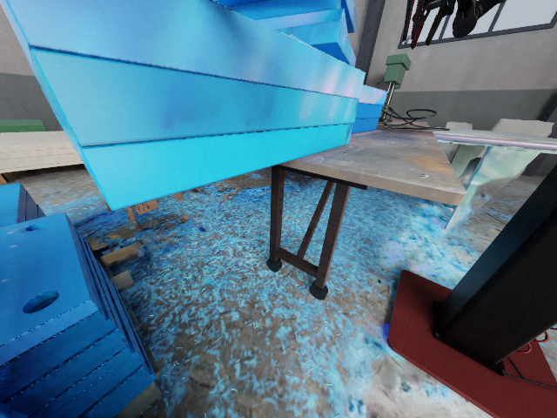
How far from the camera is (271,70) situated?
129 mm

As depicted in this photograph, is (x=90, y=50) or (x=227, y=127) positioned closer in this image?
(x=90, y=50)

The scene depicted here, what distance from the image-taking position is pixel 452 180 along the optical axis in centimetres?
15.0

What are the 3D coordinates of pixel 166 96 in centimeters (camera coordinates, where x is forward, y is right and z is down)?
(8.8, -5.7, -5.7)

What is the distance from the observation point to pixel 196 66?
94 mm

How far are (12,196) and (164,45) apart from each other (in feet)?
3.18

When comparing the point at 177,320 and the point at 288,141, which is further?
the point at 177,320

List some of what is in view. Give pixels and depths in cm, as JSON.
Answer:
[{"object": "table", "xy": [411, 172], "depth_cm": 16.6}]

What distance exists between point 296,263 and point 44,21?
2.736 ft

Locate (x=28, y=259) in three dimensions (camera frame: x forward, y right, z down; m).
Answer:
(0.358, -0.513, 0.103)

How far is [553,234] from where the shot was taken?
0.42 metres

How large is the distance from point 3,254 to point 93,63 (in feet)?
1.98

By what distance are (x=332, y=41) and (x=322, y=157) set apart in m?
0.30

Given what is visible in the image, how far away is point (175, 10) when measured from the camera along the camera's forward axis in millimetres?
80

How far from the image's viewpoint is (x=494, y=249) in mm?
568

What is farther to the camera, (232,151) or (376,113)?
(376,113)

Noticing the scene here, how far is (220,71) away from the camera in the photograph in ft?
0.34

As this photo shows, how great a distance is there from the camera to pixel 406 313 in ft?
2.50
